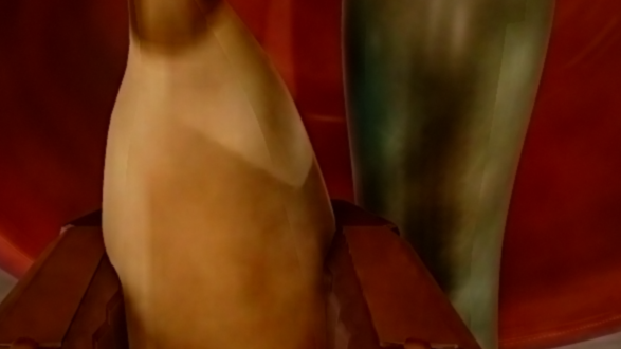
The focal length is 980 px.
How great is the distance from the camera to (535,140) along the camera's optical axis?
0.22 m

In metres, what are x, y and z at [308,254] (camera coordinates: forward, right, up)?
(0.128, 0.000, -0.010)

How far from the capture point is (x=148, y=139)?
0.12 metres

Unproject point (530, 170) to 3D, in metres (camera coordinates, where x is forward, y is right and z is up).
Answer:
(0.220, 0.049, 0.001)

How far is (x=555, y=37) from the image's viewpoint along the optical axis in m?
0.21

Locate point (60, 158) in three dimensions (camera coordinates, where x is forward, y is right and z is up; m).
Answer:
(0.187, -0.048, 0.003)

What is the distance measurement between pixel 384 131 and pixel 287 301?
4.9 cm

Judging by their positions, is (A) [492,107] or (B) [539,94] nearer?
(A) [492,107]

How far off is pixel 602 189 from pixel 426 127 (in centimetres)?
6.5

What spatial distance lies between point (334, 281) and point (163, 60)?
37mm

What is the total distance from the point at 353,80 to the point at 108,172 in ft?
0.19

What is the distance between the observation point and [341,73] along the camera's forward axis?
0.22 metres

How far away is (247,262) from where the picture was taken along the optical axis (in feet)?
0.40

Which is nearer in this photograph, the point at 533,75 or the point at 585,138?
the point at 533,75

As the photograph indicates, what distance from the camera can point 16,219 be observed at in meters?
0.18

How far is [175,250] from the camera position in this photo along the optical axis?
12.0cm

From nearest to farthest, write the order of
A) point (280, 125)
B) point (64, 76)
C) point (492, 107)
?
point (280, 125) → point (492, 107) → point (64, 76)

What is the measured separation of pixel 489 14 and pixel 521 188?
0.249ft

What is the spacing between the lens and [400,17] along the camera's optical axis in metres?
0.15

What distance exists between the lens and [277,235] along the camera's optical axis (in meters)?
0.12

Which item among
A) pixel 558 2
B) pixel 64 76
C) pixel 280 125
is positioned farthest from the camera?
pixel 558 2

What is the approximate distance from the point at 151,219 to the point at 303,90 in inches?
4.31

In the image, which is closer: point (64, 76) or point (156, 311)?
point (156, 311)
